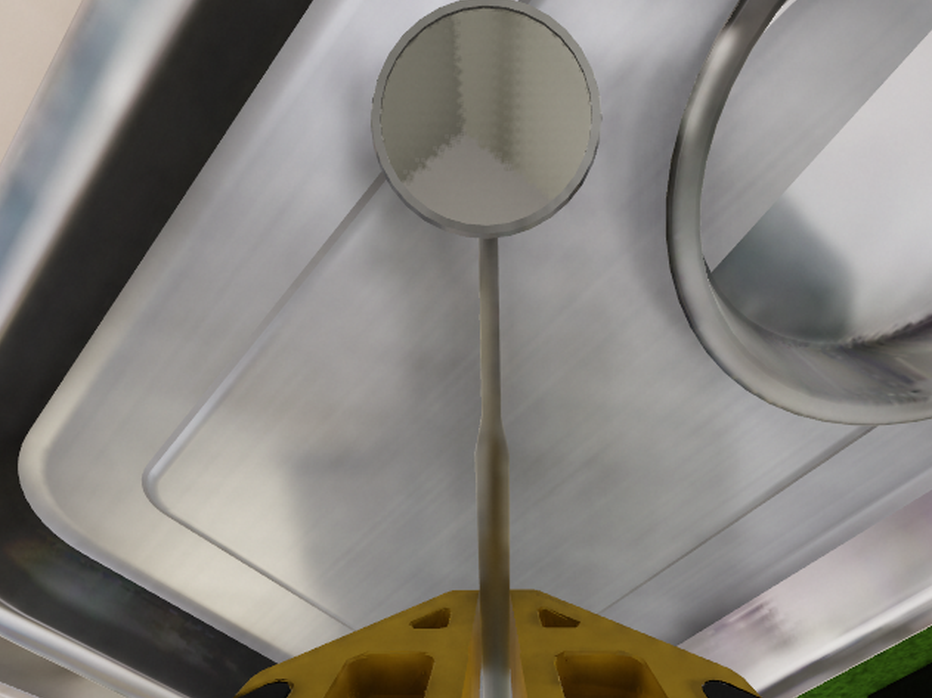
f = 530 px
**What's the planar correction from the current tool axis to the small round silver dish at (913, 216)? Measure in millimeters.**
75 mm right and 62 mm up

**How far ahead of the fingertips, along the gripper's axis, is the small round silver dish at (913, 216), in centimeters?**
~3 cm

